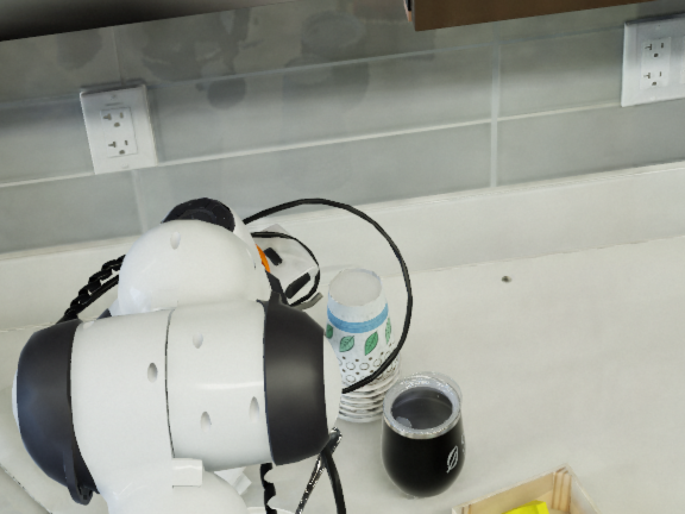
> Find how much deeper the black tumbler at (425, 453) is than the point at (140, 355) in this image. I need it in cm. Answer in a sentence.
It's 67 centimetres farther away.
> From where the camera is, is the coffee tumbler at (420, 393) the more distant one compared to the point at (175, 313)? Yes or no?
Yes.
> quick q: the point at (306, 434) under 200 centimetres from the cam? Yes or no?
Yes.
